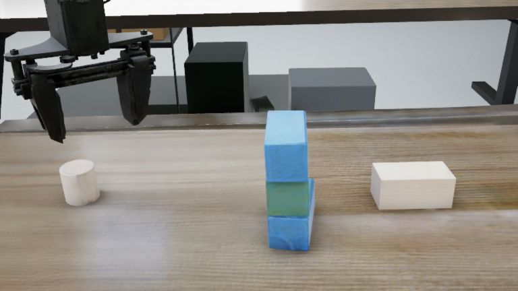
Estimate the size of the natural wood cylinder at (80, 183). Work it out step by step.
Real span ~ 4.1 cm
Edges: (74, 159), (85, 204)
Apparent span = sqrt((85 - 74)**2 + (204 - 159)**2) = 46 px
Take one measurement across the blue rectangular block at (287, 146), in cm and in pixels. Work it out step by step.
Real span ~ 2.9 cm
Edges: (263, 146), (307, 146)
Apparent span = 307 - 263 = 44 px
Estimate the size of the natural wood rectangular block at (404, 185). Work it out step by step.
Real span ~ 6.8 cm
Edges: (371, 186), (455, 184)
Apparent span = sqrt((455 - 371)**2 + (186 - 184)**2) = 84 px
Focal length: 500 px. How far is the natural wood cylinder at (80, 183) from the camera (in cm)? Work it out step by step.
Distance = focal length * real span / apparent span = 500 * 4.1 / 46 = 44.6 cm
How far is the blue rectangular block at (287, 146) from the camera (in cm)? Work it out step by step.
Distance = focal length * real span / apparent span = 500 * 2.9 / 44 = 33.0 cm
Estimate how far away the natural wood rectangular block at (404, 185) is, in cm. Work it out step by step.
Distance = focal length * real span / apparent span = 500 * 6.8 / 84 = 40.5 cm
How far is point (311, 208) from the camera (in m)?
0.38
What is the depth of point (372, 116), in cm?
56.8
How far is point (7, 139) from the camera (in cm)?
55.4
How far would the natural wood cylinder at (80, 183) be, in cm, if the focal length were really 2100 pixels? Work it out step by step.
Distance = focal length * real span / apparent span = 2100 * 4.1 / 46 = 187.2 cm
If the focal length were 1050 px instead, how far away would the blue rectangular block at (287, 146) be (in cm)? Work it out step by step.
Distance = focal length * real span / apparent span = 1050 * 2.9 / 44 = 69.2 cm
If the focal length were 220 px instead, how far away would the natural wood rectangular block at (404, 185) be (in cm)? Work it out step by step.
Distance = focal length * real span / apparent span = 220 * 6.8 / 84 = 17.8 cm
